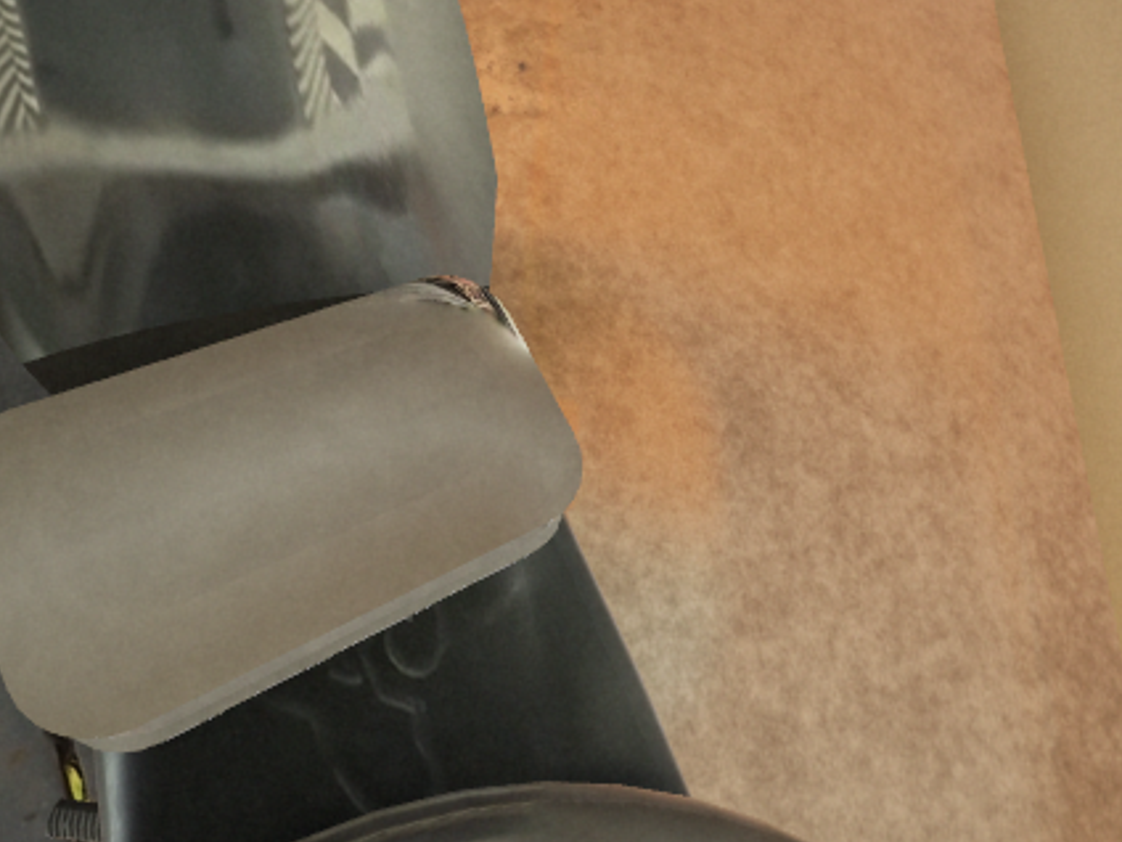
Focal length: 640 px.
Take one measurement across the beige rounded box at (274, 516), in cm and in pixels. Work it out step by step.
Actual size ≈ 11.7 cm
Opposite edges: (210, 344), (327, 659)
Size in pixels = √((327 − 210)² + (659 − 344)²) = 336 px
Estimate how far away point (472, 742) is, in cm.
29.9
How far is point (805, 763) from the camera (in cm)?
126.5
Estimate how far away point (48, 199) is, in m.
0.241
